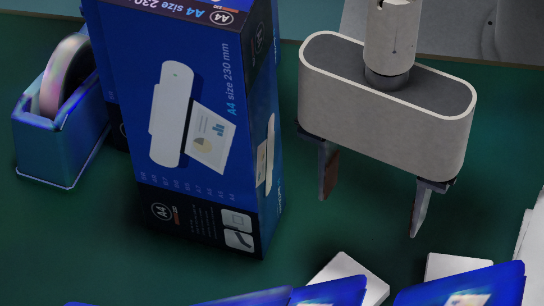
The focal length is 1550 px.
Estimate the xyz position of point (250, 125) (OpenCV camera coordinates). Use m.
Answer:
(-0.019, -0.024, 1.357)

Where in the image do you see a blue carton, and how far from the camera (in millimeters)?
(186, 179), 1467 millimeters

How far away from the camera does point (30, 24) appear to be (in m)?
1.738

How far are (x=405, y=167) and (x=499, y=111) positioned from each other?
0.351 m

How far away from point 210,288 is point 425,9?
0.728 meters

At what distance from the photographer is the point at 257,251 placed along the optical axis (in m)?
1.533

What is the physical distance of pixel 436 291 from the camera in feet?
3.910

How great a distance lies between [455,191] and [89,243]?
0.375 meters

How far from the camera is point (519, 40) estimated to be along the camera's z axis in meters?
1.972

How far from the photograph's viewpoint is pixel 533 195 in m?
1.569

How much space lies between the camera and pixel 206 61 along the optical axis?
129.7 centimetres

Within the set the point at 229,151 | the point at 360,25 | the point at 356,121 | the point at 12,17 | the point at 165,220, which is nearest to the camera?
the point at 356,121

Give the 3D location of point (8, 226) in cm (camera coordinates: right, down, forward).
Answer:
(-26.9, 7.5, 158.5)

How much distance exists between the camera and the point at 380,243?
5.077 feet

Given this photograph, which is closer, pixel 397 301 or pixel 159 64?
pixel 397 301

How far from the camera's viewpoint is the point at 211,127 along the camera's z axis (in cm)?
137.7

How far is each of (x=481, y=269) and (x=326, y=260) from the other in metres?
0.380

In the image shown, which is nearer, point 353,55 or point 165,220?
point 353,55
